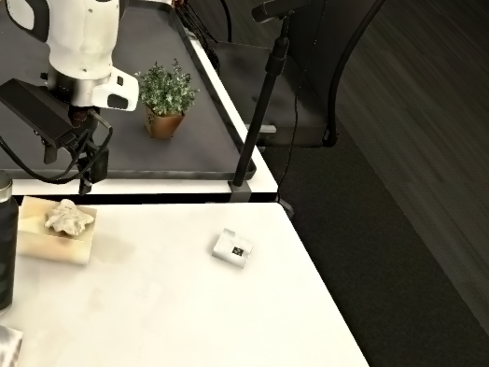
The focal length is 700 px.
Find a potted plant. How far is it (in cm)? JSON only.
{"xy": [163, 102], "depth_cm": 154.7}
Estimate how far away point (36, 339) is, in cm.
115.0
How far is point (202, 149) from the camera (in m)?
1.654
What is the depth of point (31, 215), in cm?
126.0
